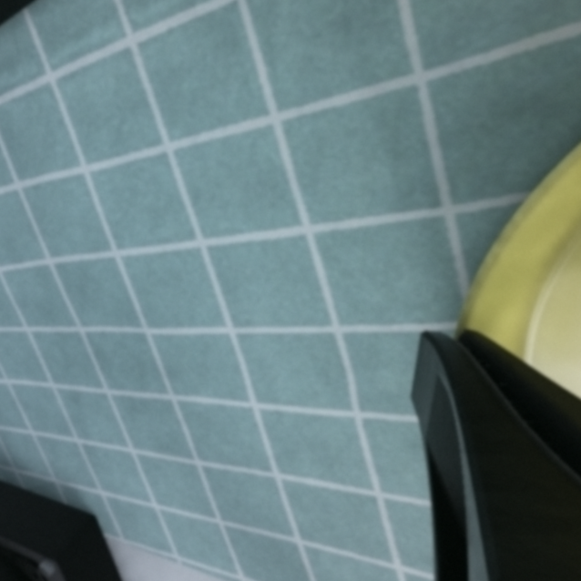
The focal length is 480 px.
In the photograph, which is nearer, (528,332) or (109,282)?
(528,332)

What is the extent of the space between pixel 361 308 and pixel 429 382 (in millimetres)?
65

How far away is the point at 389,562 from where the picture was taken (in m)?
0.229

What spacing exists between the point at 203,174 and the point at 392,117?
0.074 m

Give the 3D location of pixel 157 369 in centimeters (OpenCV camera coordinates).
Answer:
(-6.6, 3.7, 24.0)

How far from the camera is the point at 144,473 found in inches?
11.32

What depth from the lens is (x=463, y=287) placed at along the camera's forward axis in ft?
0.504

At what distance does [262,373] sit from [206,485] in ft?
0.304

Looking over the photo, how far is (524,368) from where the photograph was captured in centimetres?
9.7

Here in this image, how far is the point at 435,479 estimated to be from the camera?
0.346 feet

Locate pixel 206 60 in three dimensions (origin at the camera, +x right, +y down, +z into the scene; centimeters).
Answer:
(-2.9, -7.9, 15.2)

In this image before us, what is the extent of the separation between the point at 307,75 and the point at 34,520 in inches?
13.82

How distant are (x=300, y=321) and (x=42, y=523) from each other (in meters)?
0.271

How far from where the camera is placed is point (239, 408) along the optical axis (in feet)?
0.741

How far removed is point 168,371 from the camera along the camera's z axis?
0.236m

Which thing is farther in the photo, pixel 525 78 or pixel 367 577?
pixel 367 577

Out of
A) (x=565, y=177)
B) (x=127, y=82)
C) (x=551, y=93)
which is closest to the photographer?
(x=565, y=177)

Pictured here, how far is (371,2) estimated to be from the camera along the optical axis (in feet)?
0.407

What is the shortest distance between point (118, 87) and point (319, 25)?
0.278ft

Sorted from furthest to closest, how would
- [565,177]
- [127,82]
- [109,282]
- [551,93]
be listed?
[109,282] → [127,82] → [551,93] → [565,177]

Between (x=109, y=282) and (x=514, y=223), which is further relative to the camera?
(x=109, y=282)

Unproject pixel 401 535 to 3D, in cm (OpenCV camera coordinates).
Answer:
(4.5, 9.9, 21.8)

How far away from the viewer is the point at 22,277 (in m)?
0.255
